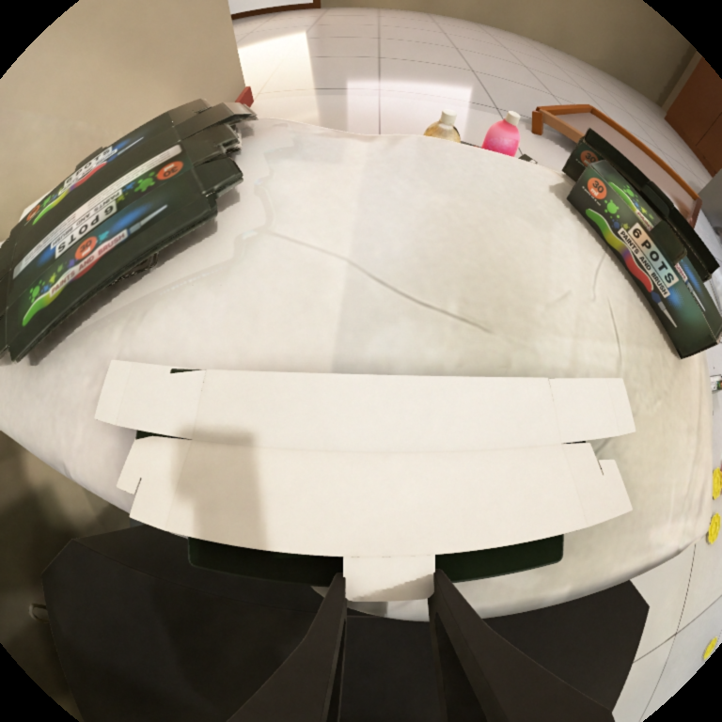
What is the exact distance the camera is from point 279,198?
0.168 meters

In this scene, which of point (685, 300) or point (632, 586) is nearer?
point (685, 300)

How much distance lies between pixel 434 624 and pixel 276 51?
70.21 inches

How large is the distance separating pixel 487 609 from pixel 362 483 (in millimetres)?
99

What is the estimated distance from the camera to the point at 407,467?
11.2cm

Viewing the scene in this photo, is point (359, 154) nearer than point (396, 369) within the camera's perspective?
No

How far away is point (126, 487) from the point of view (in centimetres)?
9.5

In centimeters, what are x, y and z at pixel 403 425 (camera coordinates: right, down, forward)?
(1.7, 2.5, 12.2)

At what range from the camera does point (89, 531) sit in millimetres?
276

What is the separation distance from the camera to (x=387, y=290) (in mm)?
161

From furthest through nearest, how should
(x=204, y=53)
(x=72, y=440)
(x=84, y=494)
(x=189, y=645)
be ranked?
(x=204, y=53) > (x=84, y=494) > (x=189, y=645) > (x=72, y=440)

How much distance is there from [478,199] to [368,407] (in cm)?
16.2

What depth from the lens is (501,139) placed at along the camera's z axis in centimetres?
44.6

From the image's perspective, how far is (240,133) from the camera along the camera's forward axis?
17.8 centimetres

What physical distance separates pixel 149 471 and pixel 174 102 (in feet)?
2.194

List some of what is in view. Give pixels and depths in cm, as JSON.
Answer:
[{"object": "unfolded white box", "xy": [383, 485], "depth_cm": 10.7}, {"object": "flattened printed cartons", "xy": [72, 258], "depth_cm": 12.3}]

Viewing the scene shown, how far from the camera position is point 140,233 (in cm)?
13.0

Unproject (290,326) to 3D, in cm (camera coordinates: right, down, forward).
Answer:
(-3.3, -1.6, 14.7)
